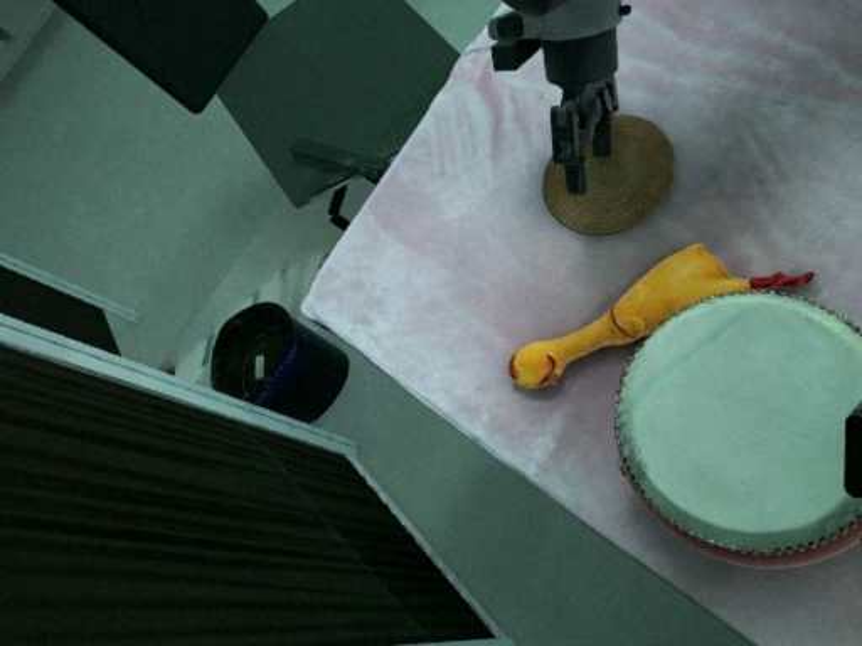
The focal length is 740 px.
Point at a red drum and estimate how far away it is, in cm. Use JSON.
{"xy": [751, 428], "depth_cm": 57.9}
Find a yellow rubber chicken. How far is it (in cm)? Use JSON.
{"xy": [542, 370], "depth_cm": 78.2}
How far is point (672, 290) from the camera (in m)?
0.733
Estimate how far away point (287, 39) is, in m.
1.687
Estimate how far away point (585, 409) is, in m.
0.776
